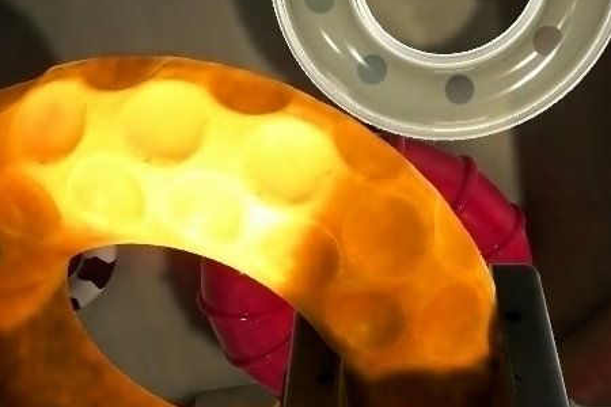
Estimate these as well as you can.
Q: The clear ring @ <405, 91> — how far ahead of the fingertips along the approach axis?
A: 8.8 centimeters.
